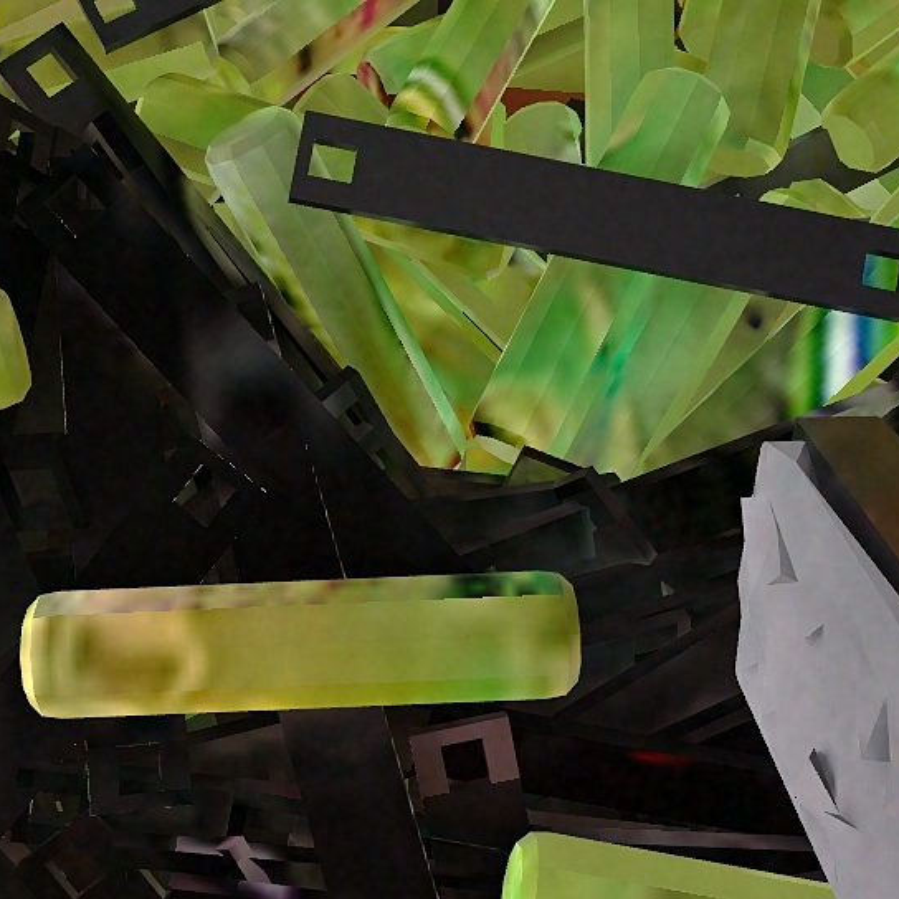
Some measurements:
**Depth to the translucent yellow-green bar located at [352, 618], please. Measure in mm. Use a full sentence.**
In camera coordinates, the translucent yellow-green bar located at [352, 618] has a depth of 92 mm.

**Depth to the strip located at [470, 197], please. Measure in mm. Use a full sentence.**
The distance between the lens and the strip located at [470, 197] is 113 mm.

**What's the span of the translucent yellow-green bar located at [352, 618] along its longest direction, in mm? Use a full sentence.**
In real life, the translucent yellow-green bar located at [352, 618] is about 38 mm long.

